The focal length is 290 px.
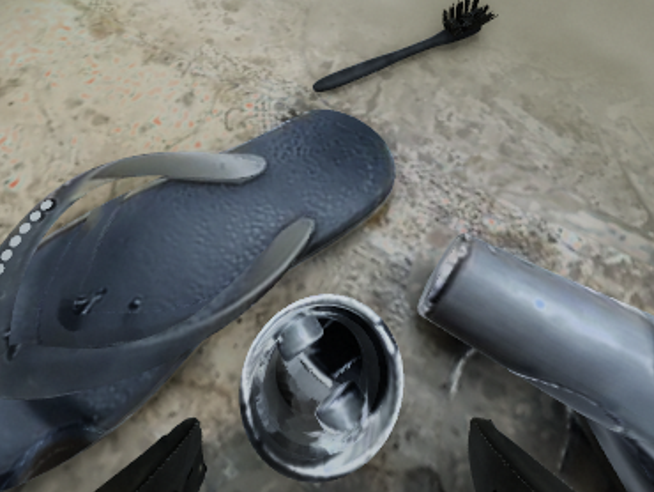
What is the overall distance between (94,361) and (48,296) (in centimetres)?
8.0

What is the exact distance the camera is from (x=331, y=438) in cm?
11.8

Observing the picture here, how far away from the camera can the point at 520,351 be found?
0.391 feet

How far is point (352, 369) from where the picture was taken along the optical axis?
6.08 inches

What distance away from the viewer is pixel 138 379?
0.16 meters

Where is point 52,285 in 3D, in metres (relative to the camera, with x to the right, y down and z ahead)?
(-0.149, 0.019, 0.168)

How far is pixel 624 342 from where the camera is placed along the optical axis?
10.7 cm

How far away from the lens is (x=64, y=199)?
0.442ft

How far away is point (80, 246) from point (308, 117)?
0.505 ft

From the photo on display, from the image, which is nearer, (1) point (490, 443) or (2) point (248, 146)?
(1) point (490, 443)

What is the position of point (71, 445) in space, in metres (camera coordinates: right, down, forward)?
(-0.118, 0.090, 0.151)

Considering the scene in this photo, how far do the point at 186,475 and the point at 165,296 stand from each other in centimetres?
10.6

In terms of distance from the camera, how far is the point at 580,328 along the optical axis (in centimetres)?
11.0

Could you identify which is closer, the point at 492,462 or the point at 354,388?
the point at 492,462

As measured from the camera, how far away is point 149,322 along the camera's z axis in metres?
0.16

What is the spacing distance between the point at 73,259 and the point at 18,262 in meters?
0.05

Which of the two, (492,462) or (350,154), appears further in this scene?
(350,154)

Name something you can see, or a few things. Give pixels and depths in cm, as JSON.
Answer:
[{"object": "grey flip flop", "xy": [55, 344], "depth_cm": 16.1}, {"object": "black brush", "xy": [460, 29], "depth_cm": 19.1}]
